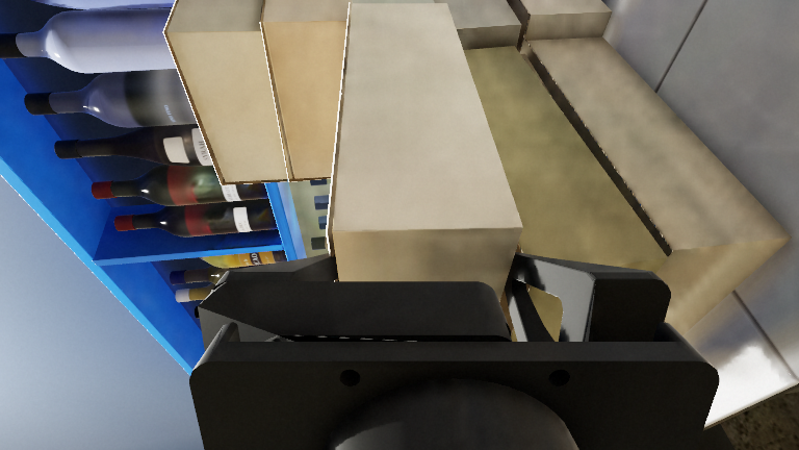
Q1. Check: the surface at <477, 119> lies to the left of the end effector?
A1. nope

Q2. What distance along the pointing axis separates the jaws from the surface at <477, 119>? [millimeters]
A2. 37 millimeters

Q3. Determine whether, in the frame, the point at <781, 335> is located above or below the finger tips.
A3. below

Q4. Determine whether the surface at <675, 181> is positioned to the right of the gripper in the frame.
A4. yep

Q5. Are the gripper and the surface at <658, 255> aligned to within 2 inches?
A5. nope

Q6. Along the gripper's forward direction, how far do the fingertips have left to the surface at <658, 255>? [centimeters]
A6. 2 centimeters

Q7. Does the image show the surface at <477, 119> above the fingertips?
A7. yep

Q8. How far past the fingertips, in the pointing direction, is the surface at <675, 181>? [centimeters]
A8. 7 centimeters

